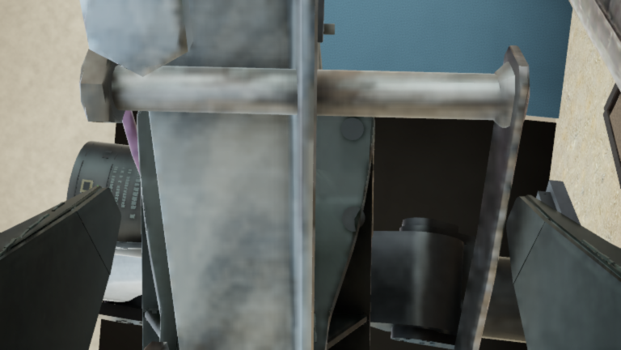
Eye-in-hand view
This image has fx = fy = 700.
So how far away from us is the metal bracket at column 258, row 83 in this picture? Answer in a sentence.
From the viewpoint of this photo, the metal bracket at column 258, row 83 is 126 millimeters away.
How far is the point at column 91, row 100 from me, looking through this camera? Answer in a sentence.
The camera sees the point at column 91, row 100 at a depth of 125 millimeters.
How much distance separates the camera from the point at column 69, row 300? Answer in a sentence.
The z-distance from the camera to the point at column 69, row 300 is 130 millimeters.
For this image, determine the depth of the point at column 174, row 165. Answer in a sentence.
The z-distance from the camera to the point at column 174, row 165 is 162 millimeters.
distance camera the point at column 382, row 312
Answer in a sentence.
The point at column 382, row 312 lies at roughly 494 millimeters from the camera.
what is the distance from camera to the point at column 119, row 249 minus the distance to the point at column 277, row 20
Answer in a sentence.
Along the optical axis, the point at column 119, row 249 lies beyond the point at column 277, row 20 by 208 millimeters.
Distance of the point at column 91, row 100 relative to the metal bracket at column 258, row 83? Answer in a sentence.
The metal bracket at column 258, row 83 and the point at column 91, row 100 are 30 millimeters apart.
Measure how far the point at column 277, row 20 and the point at column 174, row 165 are from each other. Answer in a sentence.
Going straight from the point at column 277, row 20 to the point at column 174, row 165 covers 43 millimeters.
